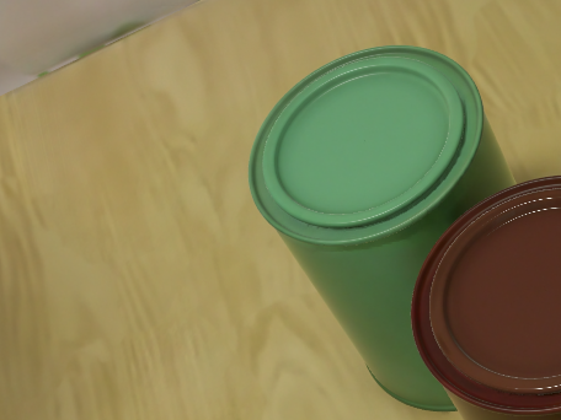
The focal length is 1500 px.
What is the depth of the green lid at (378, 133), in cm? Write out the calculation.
True size ≈ 8.7 cm
Edges: (268, 189), (458, 94)
Apparent size = √((458 - 268)² + (189 - 94)²) = 212 px
Distance = focal length · true size / apparent size = 1500 · 8.7 / 212 = 61.6 cm
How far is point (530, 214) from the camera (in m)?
0.57
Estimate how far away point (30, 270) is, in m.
0.85
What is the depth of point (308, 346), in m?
0.75
